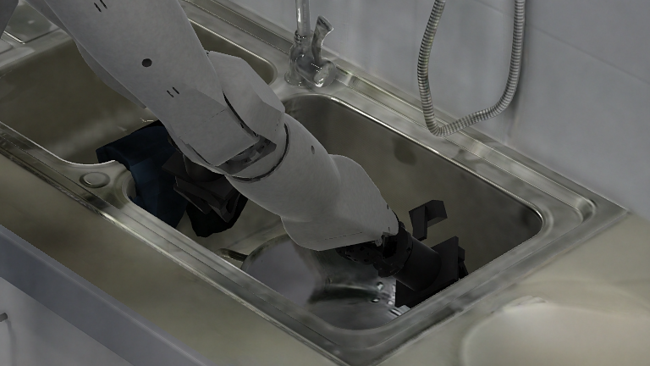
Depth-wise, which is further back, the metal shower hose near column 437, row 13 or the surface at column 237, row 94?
The metal shower hose near column 437, row 13.
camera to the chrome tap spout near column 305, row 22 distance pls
3.49 m.
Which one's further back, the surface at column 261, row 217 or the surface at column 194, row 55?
The surface at column 261, row 217.
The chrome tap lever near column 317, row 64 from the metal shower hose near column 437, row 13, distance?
0.27 m.
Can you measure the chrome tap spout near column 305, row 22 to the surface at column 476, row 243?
0.39 m.
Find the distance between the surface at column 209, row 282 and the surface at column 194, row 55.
0.50 m.
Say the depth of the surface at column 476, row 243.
3.41 m.
